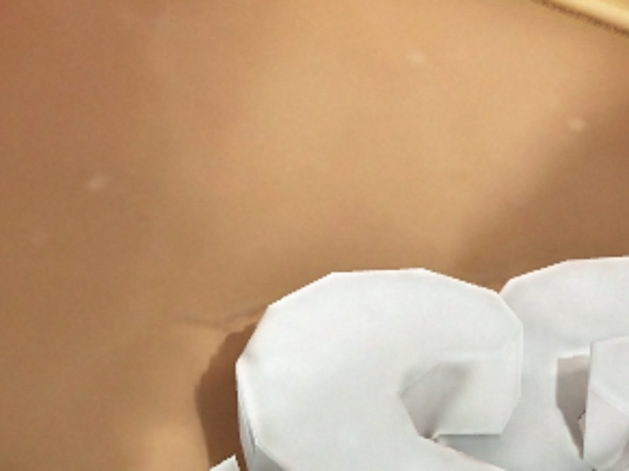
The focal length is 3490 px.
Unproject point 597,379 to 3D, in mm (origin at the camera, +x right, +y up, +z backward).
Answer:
(31, -16, -381)

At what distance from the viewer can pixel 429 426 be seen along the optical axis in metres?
0.390

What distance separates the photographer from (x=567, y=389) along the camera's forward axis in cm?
39.9

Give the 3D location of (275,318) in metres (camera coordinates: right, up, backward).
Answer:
(-0.004, -0.009, -0.387)

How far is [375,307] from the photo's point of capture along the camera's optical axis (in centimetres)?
38.8

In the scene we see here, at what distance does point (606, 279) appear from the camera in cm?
40.9

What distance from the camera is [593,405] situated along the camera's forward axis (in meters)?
0.383

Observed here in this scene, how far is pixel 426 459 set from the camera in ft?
1.227

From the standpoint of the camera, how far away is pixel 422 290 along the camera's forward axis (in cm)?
38.9

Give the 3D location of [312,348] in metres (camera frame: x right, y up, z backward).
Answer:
(0.000, -0.012, -0.384)

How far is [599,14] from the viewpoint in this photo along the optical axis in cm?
45.6

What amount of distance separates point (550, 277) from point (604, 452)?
0.099 feet

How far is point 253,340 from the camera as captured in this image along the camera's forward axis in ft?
1.263
